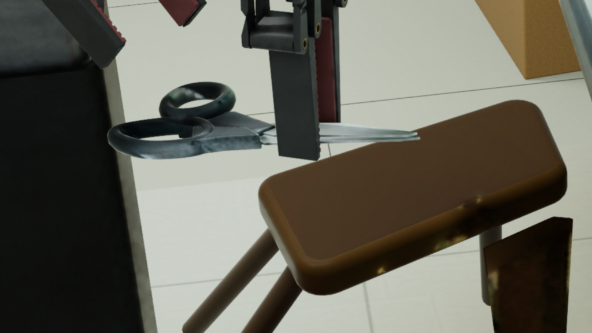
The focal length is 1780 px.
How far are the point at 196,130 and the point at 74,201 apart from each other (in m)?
0.407

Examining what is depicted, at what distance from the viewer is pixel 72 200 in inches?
54.71

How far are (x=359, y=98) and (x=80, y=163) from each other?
4.980 feet

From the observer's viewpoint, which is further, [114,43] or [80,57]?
[80,57]

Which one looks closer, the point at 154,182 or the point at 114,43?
the point at 114,43

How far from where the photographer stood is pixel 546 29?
282.7 cm

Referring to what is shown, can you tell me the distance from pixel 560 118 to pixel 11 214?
1509 millimetres

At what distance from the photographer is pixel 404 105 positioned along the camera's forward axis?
2.832m

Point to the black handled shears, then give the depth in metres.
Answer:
(211,119), 1.022 metres

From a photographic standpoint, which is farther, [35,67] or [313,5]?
[35,67]

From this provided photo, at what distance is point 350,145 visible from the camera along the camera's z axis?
8.982 ft

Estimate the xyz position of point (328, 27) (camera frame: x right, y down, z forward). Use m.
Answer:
(0.018, -0.075, 0.959)

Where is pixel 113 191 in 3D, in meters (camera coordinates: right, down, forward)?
(-0.143, 0.020, 1.394)

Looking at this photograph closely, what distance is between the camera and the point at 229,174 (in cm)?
269.4

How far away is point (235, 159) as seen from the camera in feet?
8.963

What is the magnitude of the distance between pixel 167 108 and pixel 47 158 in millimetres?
359

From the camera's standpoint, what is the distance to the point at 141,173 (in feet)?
8.923

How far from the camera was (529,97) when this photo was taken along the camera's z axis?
2821 mm
